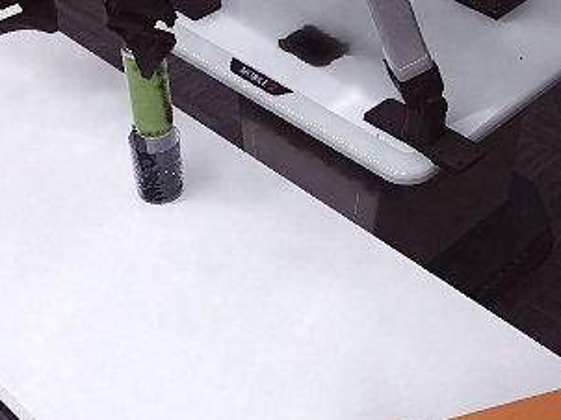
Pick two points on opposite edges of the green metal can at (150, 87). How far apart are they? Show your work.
Real span ≈ 5.6 cm
Endpoints: (128, 92), (168, 85)
Span in pixels = √((168 − 128)² + (92 − 85)²) = 41 px
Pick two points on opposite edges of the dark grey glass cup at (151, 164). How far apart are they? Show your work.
Real span ≈ 7.6 cm
Endpoints: (131, 164), (183, 164)
Span in pixels = 183 − 131 = 52 px
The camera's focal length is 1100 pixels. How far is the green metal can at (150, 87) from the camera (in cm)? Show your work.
Depth = focal length × real span / span in pixels = 1100 × 5.6 / 41 = 150.2 cm
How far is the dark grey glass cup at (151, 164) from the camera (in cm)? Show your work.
Depth = focal length × real span / span in pixels = 1100 × 7.6 / 52 = 160.8 cm
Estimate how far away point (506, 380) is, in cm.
138.3
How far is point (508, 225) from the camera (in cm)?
246.0
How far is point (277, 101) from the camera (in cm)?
182.4
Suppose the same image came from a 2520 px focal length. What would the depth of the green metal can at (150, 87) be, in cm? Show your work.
Depth = focal length × real span / span in pixels = 2520 × 5.6 / 41 = 344.2 cm
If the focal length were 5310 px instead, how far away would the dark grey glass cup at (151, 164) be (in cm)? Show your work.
Depth = focal length × real span / span in pixels = 5310 × 7.6 / 52 = 776.1 cm
